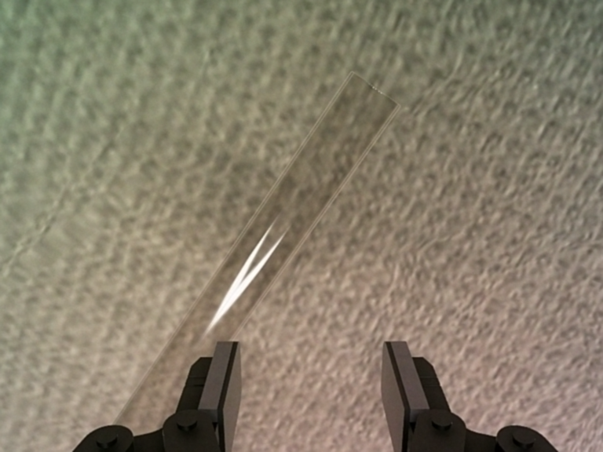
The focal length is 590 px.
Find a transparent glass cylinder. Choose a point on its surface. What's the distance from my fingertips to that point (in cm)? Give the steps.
Where the fingertips would meet: at (311, 373), depth ~ 18.8 cm
Transparent glass cylinder: at (246, 289), depth ~ 20.3 cm
Forward = object depth - fingertip depth = 20.3 - 18.8 = 1.5 cm
Right of the fingertips ~ -2.2 cm
Down from the fingertips ~ -2.5 cm
Straight-line distance = sqrt(forward**2 + right**2 + down**2) = sqrt(1.5**2 + (-2.2)**2 + (-2.5)**2) = 3.7 cm
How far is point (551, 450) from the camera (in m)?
0.14
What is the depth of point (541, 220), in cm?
22.0
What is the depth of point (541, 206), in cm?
21.8
